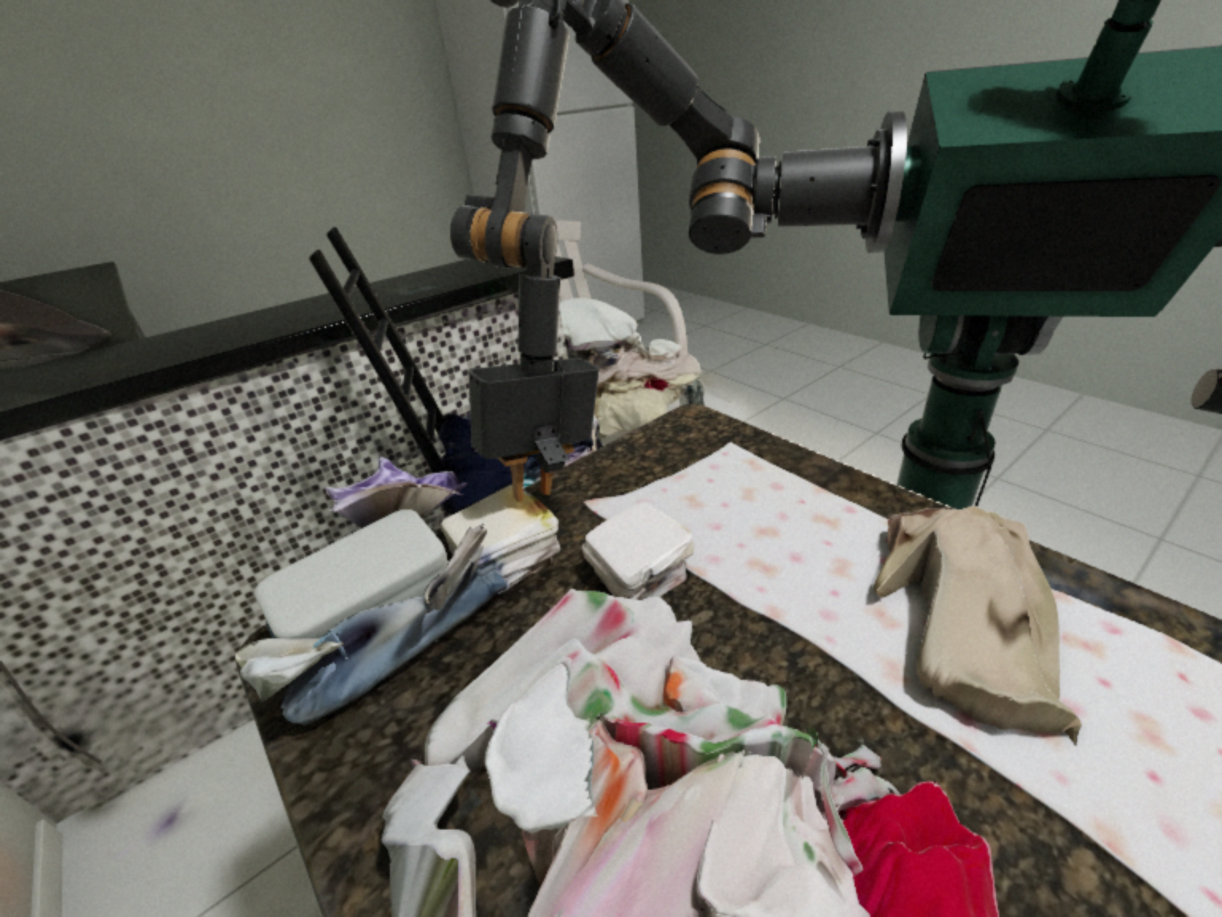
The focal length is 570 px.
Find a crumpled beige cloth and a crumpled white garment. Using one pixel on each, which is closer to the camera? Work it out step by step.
Crumpled beige cloth: pixel (1003, 663), depth: about 49.8 cm
Crumpled white garment: pixel (535, 755), depth: about 41.2 cm
Compare the depths: 41.2 < 49.8
Closer to the camera: crumpled white garment
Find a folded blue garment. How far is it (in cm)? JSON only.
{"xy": [361, 655], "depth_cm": 54.4}
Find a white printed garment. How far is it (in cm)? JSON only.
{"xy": [608, 688], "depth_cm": 44.1}
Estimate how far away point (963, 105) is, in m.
0.650
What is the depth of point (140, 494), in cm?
109.0
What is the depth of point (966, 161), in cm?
62.2
